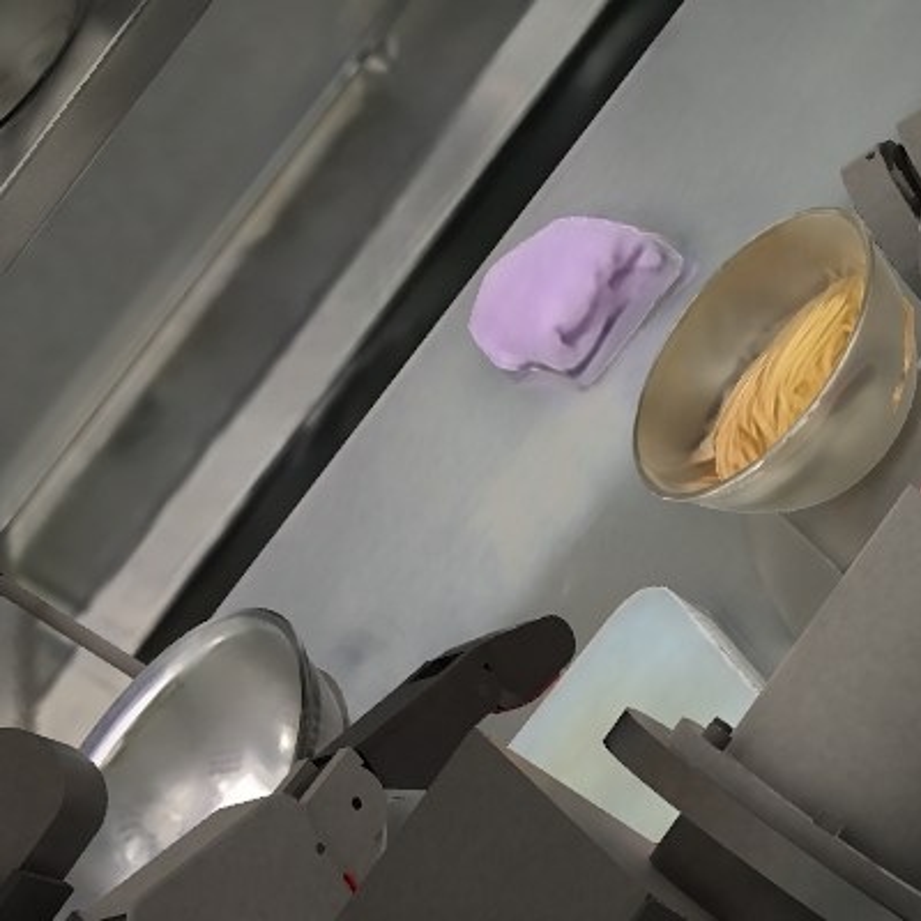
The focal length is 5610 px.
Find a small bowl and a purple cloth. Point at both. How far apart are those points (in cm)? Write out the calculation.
Small bowl: pixel (691, 362), depth ≈ 289.7 cm
Purple cloth: pixel (576, 335), depth ≈ 311.1 cm
Gap in the image plane ≈ 6.8 cm
Depth gap = 311.1 - 289.7 = 21.4 cm
Distance = sqrt(gap in the image plane^2 + depth gap^2) = sqrt(6.8^2 + 21.4^2) = 22.5 cm
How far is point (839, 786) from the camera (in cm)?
199.4
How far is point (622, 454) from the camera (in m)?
3.035
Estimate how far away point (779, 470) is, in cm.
277.1
